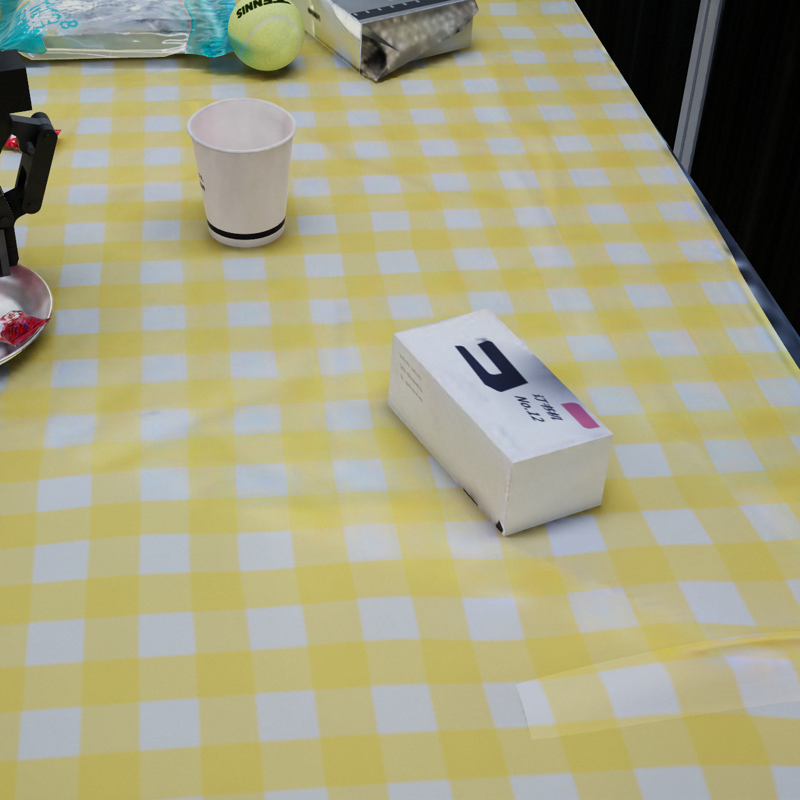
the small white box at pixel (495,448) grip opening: 0.08 m
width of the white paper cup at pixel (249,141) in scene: 0.06 m
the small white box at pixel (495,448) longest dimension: 0.14 m
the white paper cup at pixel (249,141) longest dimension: 0.11 m
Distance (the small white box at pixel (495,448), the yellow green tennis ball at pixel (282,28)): 0.55 m
